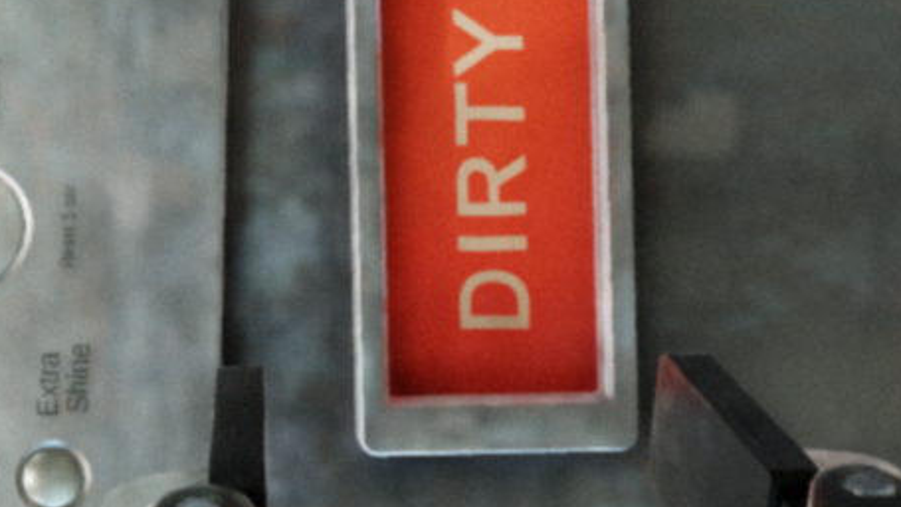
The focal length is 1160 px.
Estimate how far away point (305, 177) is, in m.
0.207
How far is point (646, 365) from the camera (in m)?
0.206
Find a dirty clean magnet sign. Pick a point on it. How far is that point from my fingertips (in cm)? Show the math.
Where the fingertips would meet: at (455, 411), depth ≈ 17.4 cm
Dirty clean magnet sign: at (505, 292), depth ≈ 20.3 cm
Ahead = object depth - fingertip depth = 20.3 - 17.4 = 2.9 cm
Right of the fingertips ≈ 1.3 cm
Down from the fingertips ≈ -1.9 cm
Distance = sqrt(ahead^2 + right^2 + down^2) = sqrt(2.9^2 + 1.3^2 + (-1.9)^2) = 3.7 cm
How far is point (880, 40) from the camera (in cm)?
20.9
